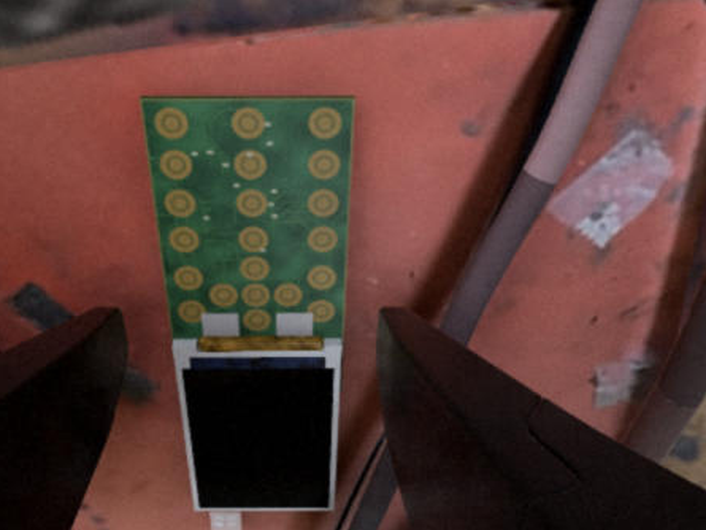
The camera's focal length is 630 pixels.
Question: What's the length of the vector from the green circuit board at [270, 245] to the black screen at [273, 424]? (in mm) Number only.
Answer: 41

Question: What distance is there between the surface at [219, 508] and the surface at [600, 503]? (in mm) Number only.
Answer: 111

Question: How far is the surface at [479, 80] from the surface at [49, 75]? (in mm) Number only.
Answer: 66

